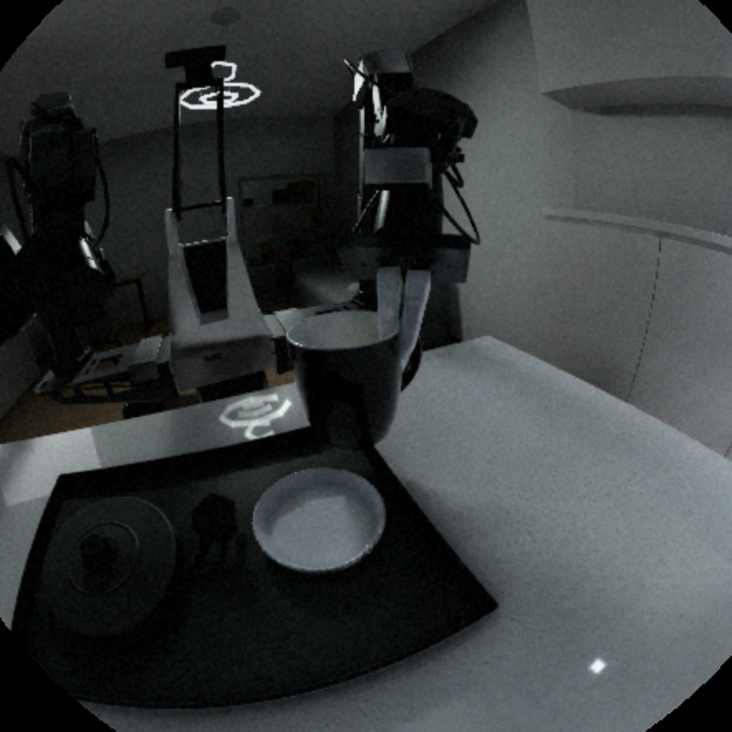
- Please estimate how far the white saucer near (x=346, y=512) lies from the black cup near (x=360, y=394). Report lengths in inches. Just the number.
= 4
- Find the depth of the white saucer near (x=346, y=512). Report lengths in inches. Just the number.
= 9
- For this image, determine the depth of the black cup near (x=360, y=394). Report lengths in inches. Just the number.
= 9
- The spot at (x=582, y=62) is further than the spot at (x=429, y=482) by how much? Report lengths in inches. Just the number.
= 18
- Need to know the nearer one: the spot at (x=325, y=593) or the spot at (x=592, y=424).
= spot at (x=325, y=593)
